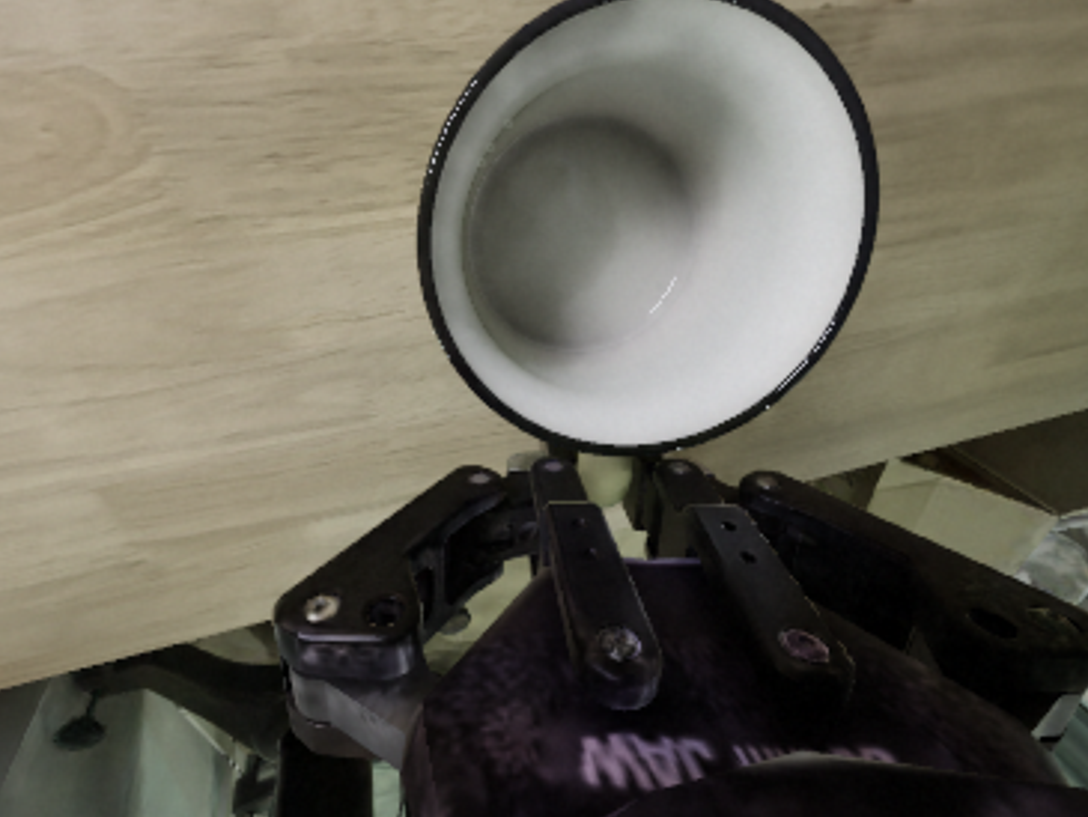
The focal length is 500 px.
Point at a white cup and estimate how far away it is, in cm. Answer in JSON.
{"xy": [570, 177], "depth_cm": 17.1}
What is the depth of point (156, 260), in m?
0.176
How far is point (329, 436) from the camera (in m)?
0.234
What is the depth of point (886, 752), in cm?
6.1
